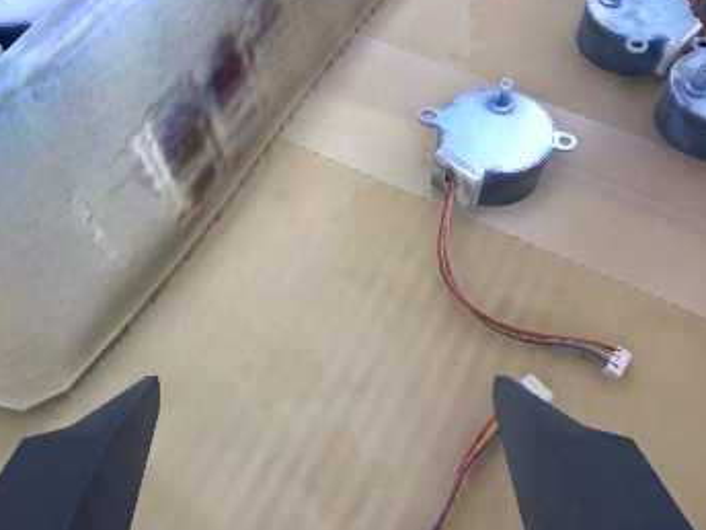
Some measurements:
Input: Quick check: how far is the multicoloured cable at pixel (x=491, y=426) from the grey round wired module at pixel (x=507, y=155)?
A) 189 mm B) 87 mm C) 128 mm
Output: B
Input: Verify: the grey round wired module at pixel (x=507, y=155) has smaller depth from the camera than the multicoloured cable at pixel (x=491, y=426).
A) No B) Yes
Output: A
Input: If I drew a straight line from the spot at pixel (x=150, y=514) to the spot at pixel (x=594, y=339), how long would it be?
A) 277 mm B) 133 mm
Output: B
Input: Quick check: how far is the spot at pixel (x=698, y=235) from the spot at pixel (x=561, y=25)?
A) 105 mm B) 72 mm C) 152 mm D) 222 mm
Output: A
Input: Does the spot at pixel (x=341, y=512) sit beyond the 110 mm mark from the camera?
A) Yes B) No
Output: A
Input: What's the depth of the spot at pixel (x=397, y=418) in this frame?
A) 363 mm B) 130 mm C) 606 mm D) 218 mm
Output: D
